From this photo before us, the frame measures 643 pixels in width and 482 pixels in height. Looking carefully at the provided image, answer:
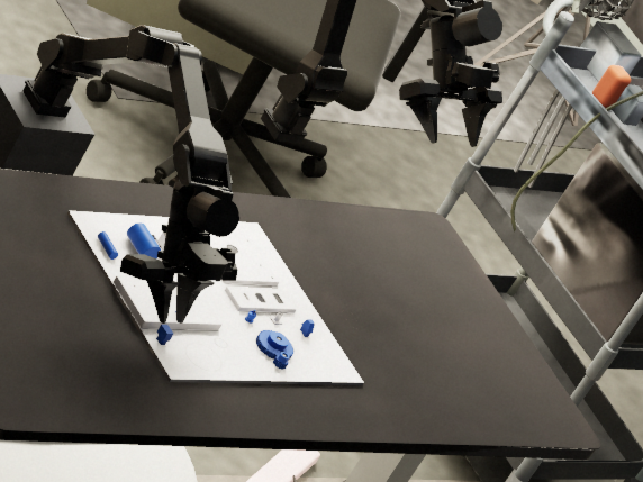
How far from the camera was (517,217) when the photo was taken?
583.6cm

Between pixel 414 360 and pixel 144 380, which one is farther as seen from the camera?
pixel 414 360

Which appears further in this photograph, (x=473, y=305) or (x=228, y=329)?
(x=473, y=305)

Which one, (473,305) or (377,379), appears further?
(473,305)

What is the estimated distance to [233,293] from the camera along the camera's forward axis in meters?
4.327

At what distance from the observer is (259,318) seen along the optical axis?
4322 mm

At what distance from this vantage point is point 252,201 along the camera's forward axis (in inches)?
181.40

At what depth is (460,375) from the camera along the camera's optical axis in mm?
4489

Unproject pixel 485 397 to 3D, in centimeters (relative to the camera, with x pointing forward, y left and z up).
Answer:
(447.4, -26.8, -25.6)

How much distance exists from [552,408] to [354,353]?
38.1 cm

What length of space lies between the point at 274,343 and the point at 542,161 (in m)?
1.566

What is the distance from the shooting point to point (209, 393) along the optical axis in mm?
4107

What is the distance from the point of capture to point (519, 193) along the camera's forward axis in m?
5.666

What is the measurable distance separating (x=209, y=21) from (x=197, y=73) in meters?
1.854

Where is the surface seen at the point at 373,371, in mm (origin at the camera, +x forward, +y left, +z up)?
(4374, -84, -209)

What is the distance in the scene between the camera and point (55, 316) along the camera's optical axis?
407.3 cm

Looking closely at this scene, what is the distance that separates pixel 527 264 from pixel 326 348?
1.385 metres
